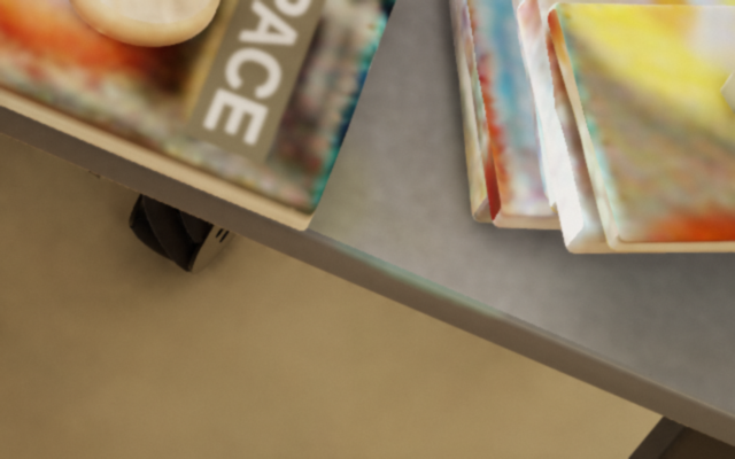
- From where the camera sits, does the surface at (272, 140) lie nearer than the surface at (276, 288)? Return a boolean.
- true
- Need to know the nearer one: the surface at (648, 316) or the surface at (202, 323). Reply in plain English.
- Closer: the surface at (648, 316)
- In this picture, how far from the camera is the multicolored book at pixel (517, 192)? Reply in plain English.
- It's 1.16m away.
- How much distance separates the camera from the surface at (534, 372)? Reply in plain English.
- The surface at (534, 372) sits about 2.06m away.
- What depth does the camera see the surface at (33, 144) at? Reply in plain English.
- Estimated at 1.17m.
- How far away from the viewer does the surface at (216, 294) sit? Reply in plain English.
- It's about 2.01m away.
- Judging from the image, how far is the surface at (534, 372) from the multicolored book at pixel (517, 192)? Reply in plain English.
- Straight line: 0.92m.
